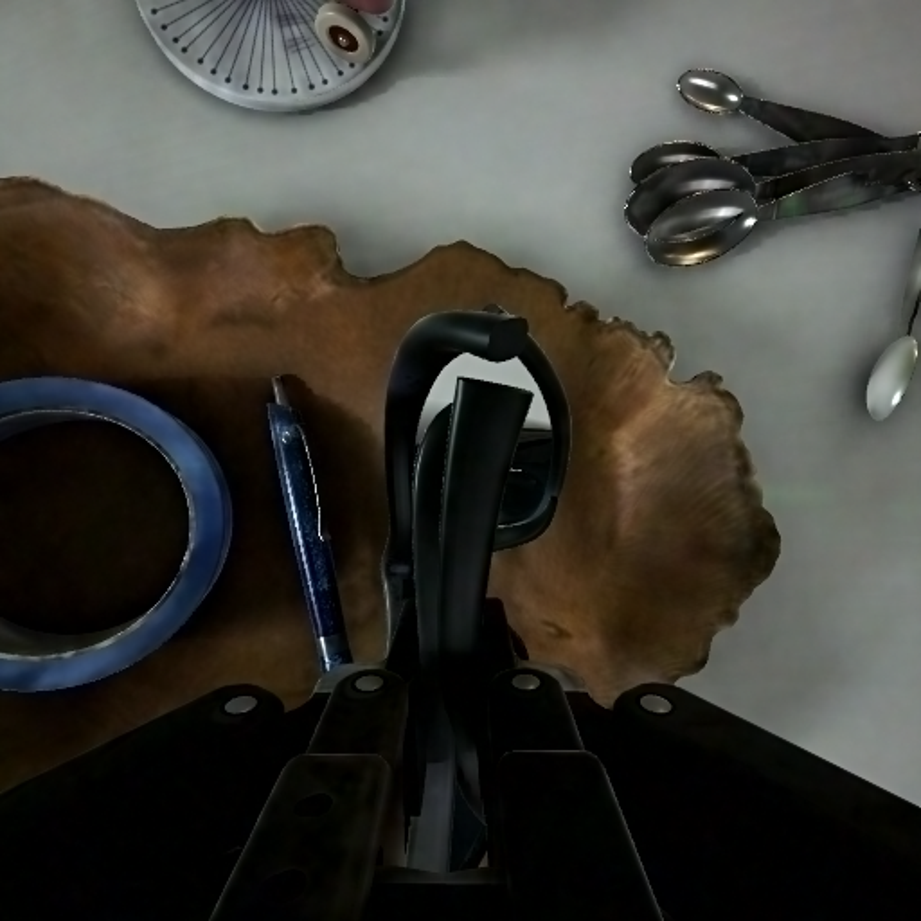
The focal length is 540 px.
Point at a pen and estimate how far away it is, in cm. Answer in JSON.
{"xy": [312, 517], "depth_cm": 18.3}
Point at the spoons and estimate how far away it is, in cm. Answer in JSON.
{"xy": [715, 213], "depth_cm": 22.4}
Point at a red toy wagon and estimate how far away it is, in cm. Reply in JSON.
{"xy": [337, 17], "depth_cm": 18.9}
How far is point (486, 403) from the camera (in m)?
0.079
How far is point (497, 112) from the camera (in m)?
0.224
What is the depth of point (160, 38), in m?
0.203
